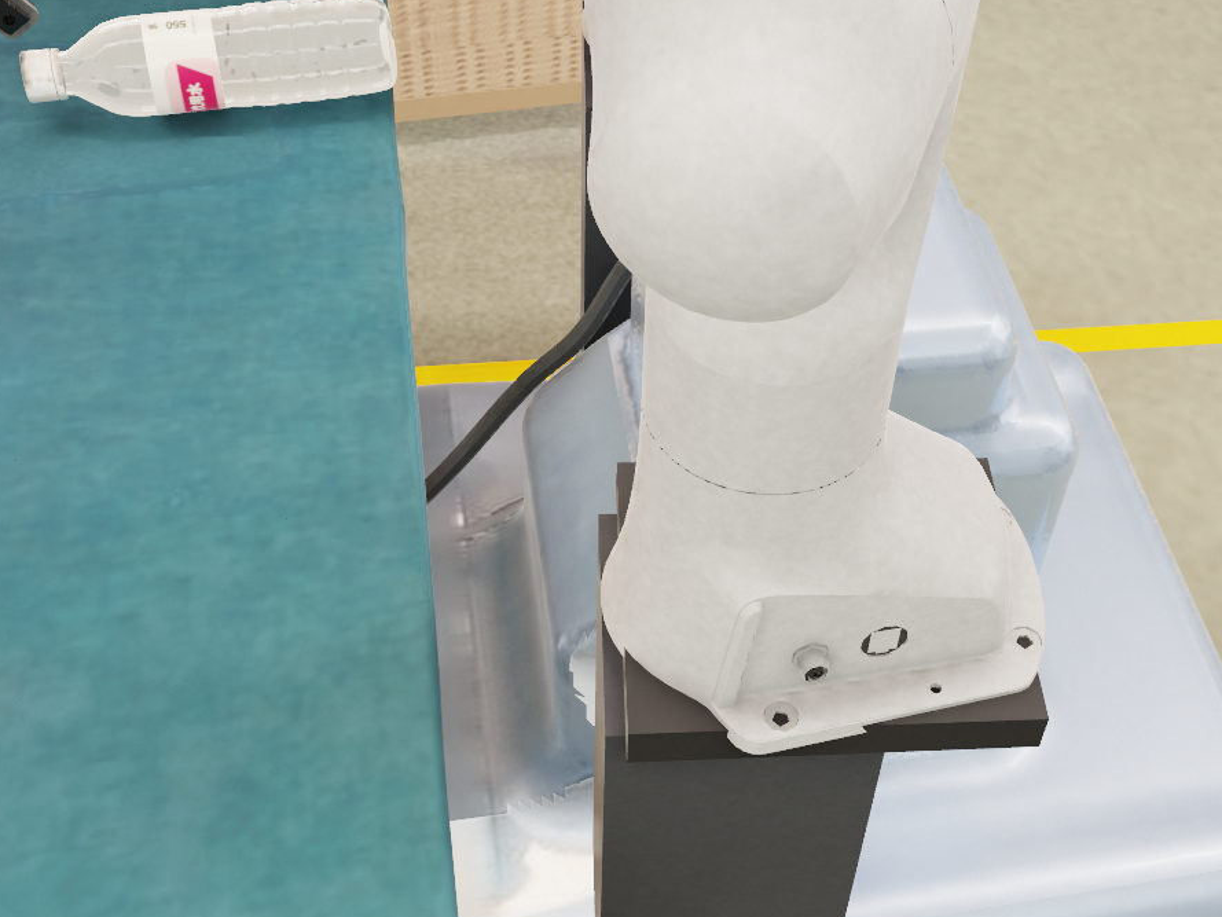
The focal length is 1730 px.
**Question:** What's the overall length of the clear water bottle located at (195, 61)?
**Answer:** Approximately 20.2cm.

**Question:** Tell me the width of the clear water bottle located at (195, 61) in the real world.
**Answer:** Approximately 6.1cm.

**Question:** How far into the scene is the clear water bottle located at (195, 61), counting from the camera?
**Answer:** Approximately 107.2cm.

